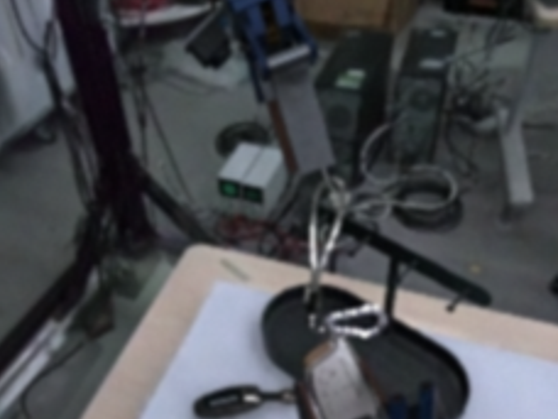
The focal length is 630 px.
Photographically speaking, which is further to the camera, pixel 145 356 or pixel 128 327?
pixel 128 327

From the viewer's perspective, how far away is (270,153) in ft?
6.722

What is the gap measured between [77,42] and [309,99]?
4.322 feet

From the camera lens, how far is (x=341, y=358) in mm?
427

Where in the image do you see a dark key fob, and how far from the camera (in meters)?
[231,395], 0.796 meters

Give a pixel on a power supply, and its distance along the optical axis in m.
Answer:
(233, 175), 1.961 m

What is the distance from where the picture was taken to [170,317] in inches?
37.23

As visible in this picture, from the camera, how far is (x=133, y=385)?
849mm

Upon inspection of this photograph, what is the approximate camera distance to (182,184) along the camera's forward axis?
2.194 meters

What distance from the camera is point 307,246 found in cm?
194.9

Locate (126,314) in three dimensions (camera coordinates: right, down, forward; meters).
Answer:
(-0.442, 0.303, 1.742)

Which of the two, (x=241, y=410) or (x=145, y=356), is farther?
(x=145, y=356)

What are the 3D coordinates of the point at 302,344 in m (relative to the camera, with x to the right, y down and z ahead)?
(0.032, 0.192, 0.876)

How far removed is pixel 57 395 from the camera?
5.029 ft

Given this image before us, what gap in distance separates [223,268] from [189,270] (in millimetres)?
57

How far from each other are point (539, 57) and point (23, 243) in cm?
169.8

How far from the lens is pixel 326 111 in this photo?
1999mm

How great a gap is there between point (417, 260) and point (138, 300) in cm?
120.9

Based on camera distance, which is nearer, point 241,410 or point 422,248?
point 241,410
